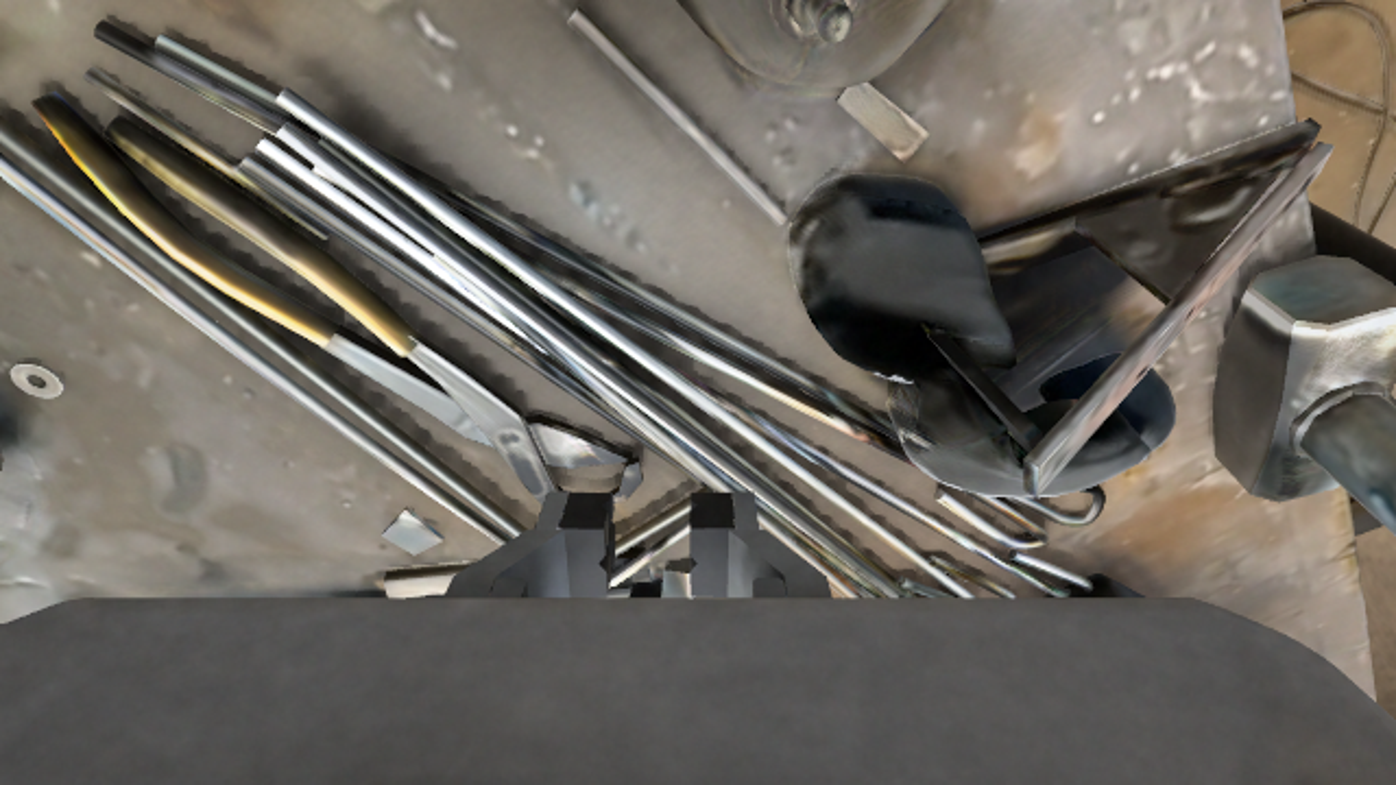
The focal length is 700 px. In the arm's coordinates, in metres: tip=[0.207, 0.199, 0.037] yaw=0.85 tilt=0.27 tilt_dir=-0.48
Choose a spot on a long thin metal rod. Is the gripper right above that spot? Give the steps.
Long thin metal rod: at (624, 404)
Spot straight below the gripper: (647, 253)
Gap right in the image ≈ -0.012 m
Gap up in the image ≈ -0.065 m
Image right, in the arm's axes = (cos(yaw), sin(yaw)) = (cos(0.85), sin(0.85)) = (0.660, 0.751)
Image up, in the arm's axes = (-sin(yaw), cos(yaw)) = (-0.751, 0.660)
Move = gap right × image right + gap up × image up = -0.012 × (0.660, 0.751) + (-0.065) × (-0.751, 0.660) = (0.041, -0.052) m
New position = tip + move = (0.207, 0.199) + (0.041, -0.052) = (0.248, 0.147) m
Length of the move = √(0.041² + (-0.052)²) = 0.066 m
Lined up (within 0.02 m)? 0.066 ≥ 0.02, so no
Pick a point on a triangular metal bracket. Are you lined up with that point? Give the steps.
Triangular metal bracket: at (1207, 197)
Spot straight below the gripper: (647, 253)
Gap right in the image ≈ 0.202 m
Gap up in the image ≈ 0.024 m
Image right, in the arm's axes = (cos(yaw), sin(yaw)) = (cos(0.85), sin(0.85)) = (0.660, 0.751)
Image up, in the arm's axes = (-sin(yaw), cos(yaw)) = (-0.751, 0.660)
Move = gap right × image right + gap up × image up = 0.202 × (0.660, 0.751) + 0.024 × (-0.751, 0.660) = (0.115, 0.168) m
New position = tip + move = (0.207, 0.199) + (0.115, 0.168) = (0.322, 0.367) m
Length of the move = √(0.115² + 0.168²) = 0.204 m
Lined up (within 0.02 m)? 0.204 ≥ 0.02, so no
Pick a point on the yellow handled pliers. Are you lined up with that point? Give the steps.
Yellow handled pliers: at (452, 400)
Spot straight below the gripper: (647, 253)
Gap right in the image ≈ -0.085 m
Gap up in the image ≈ -0.063 m
Image right, in the arm's axes = (cos(yaw), sin(yaw)) = (cos(0.85), sin(0.85)) = (0.660, 0.751)
Image up, in the arm's axes = (-sin(yaw), cos(yaw)) = (-0.751, 0.660)
Move = gap right × image right + gap up × image up = -0.085 × (0.660, 0.751) + (-0.063) × (-0.751, 0.660) = (-0.009, -0.105) m
New position = tip + move = (0.207, 0.199) + (-0.009, -0.105) = (0.198, 0.094) m
Length of the move = √((-0.009)² + (-0.105)²) = 0.105 m
Lined up (within 0.02 m)? 0.105 ≥ 0.02, so no
